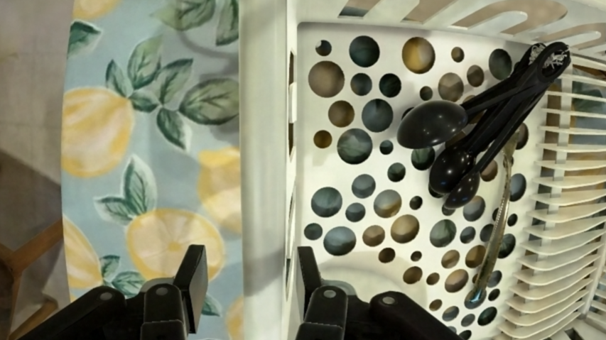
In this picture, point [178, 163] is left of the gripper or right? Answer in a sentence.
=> Aligning the TCP with point [178, 163] requires a shift to the left.
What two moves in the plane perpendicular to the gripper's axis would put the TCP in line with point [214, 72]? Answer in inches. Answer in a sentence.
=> Before approaching point [214, 72], the arm must first move 1.2 in left and 3.4 in up.
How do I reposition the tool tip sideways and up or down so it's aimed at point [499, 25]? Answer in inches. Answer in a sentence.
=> Relative to where the gripper currently aims, point [499, 25] lies 6.5 in right and 4.9 in up.
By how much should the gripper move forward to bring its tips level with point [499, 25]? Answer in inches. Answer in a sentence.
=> Counting only the direction the gripper points, point [499, 25] is ahead of the jaw tips by 2.7 in.
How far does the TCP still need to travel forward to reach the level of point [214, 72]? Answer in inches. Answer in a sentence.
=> The approach depth from the fingertips to point [214, 72] is about 4.5 in.
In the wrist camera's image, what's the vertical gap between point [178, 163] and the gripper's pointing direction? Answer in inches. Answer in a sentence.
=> To bring the jaws onto point [178, 163] vertically in the wrist view, the gripper should travel 0.8 in up.
